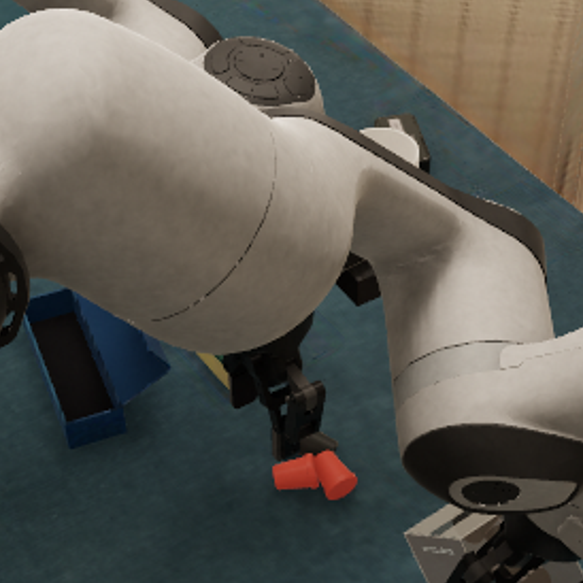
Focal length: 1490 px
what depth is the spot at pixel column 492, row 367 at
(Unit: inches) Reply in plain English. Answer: As far as I can tell, the spot at pixel column 492, row 367 is 31.3 inches from the camera.
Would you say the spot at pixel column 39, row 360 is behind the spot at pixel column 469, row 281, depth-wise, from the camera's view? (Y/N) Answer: Y
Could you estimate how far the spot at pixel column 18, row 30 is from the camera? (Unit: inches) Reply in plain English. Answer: The spot at pixel column 18, row 30 has a depth from the camera of 23.1 inches.
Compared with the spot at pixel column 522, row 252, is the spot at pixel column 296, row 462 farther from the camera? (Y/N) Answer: Y
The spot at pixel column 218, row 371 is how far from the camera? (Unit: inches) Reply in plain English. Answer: Along the camera's viewing axis, the spot at pixel column 218, row 371 is 51.9 inches out.
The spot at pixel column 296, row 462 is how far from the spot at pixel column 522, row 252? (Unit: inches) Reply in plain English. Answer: The direct distance between the spot at pixel column 522, row 252 and the spot at pixel column 296, row 462 works out to 16.9 inches.
